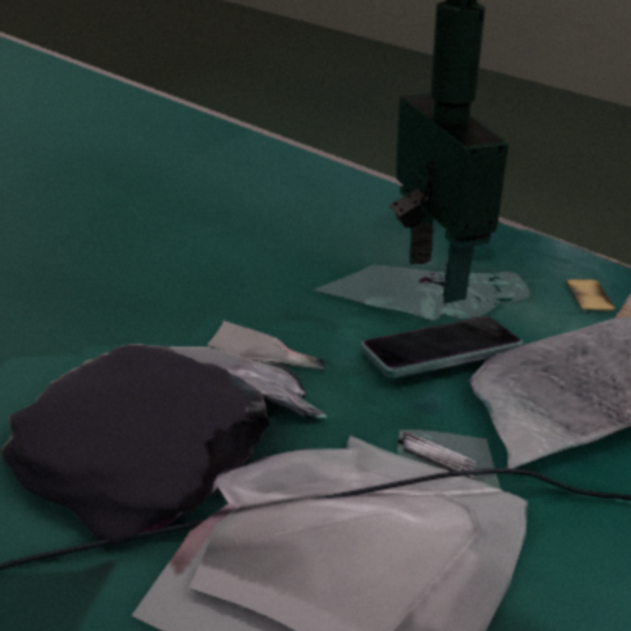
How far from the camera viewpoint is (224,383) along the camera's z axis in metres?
0.780

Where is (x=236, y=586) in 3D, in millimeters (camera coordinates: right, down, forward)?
(-60, 204, 606)

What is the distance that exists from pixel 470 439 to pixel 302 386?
0.176 metres

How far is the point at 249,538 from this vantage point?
0.646 meters

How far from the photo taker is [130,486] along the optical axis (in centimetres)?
66.4

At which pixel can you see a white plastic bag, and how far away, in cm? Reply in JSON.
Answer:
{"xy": [286, 559], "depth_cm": 62.5}

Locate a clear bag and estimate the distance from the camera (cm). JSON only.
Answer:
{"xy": [389, 283], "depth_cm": 97.8}

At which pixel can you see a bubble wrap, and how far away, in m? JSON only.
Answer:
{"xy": [531, 422], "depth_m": 0.762}

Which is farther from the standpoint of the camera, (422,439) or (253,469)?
(422,439)

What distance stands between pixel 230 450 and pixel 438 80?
1.272 ft

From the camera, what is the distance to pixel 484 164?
0.762 meters

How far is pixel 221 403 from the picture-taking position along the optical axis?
2.435ft

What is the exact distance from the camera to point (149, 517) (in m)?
0.660

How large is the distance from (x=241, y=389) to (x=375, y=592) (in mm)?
251

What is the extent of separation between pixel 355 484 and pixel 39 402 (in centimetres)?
28.5

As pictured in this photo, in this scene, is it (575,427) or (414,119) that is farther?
(414,119)

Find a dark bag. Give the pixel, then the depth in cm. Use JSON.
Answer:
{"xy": [108, 450], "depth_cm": 68.7}

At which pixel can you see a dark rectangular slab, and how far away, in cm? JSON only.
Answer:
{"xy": [420, 345], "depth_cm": 86.7}

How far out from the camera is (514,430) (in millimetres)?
753

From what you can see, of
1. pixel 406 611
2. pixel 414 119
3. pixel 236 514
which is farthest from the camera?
pixel 414 119

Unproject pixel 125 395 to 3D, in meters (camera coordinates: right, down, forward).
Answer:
(-0.167, 0.073, 0.738)

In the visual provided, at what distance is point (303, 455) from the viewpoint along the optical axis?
0.732 m
